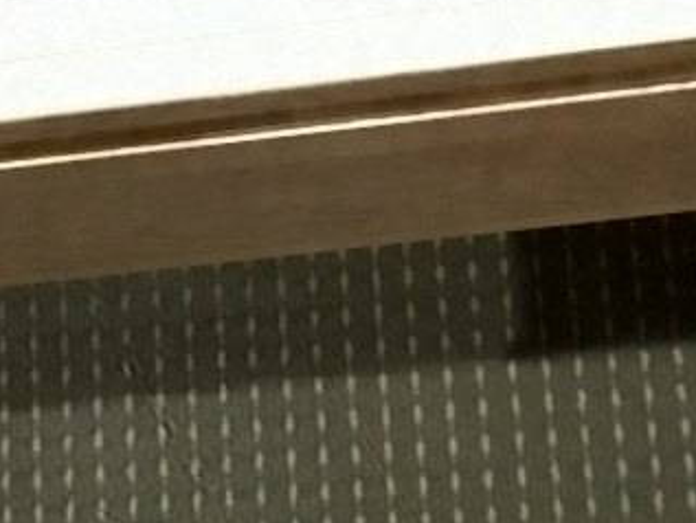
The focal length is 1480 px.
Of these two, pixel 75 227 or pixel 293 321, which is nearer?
pixel 75 227

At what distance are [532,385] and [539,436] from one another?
40mm

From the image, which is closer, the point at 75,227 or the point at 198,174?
the point at 198,174

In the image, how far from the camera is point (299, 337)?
3.853 feet

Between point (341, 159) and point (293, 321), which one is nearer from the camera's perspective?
point (341, 159)

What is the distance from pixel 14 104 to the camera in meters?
0.441

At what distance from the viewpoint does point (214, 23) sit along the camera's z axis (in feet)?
2.095

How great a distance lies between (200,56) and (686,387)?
765 millimetres

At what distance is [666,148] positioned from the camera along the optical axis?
51.7 cm

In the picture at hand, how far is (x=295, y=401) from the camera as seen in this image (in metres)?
1.164

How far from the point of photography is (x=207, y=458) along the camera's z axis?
1164 mm

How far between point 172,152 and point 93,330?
2.428 feet

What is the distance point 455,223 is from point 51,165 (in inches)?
6.99

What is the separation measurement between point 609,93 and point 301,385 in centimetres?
73.0

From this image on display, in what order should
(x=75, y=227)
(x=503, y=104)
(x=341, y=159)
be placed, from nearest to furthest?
1. (x=503, y=104)
2. (x=341, y=159)
3. (x=75, y=227)

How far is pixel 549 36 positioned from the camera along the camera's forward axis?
422 mm

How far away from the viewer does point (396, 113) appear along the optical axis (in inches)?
18.42

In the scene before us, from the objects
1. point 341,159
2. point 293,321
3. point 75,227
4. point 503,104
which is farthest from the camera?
point 293,321

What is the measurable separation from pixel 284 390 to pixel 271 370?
19 mm

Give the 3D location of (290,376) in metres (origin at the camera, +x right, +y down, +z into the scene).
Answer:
(-0.045, 0.091, 1.169)

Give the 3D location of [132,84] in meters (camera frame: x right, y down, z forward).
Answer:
(-0.062, -0.051, 0.437)

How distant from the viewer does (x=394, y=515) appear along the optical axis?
1133 mm

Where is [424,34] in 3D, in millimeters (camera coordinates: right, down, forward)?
(22, -65, 427)
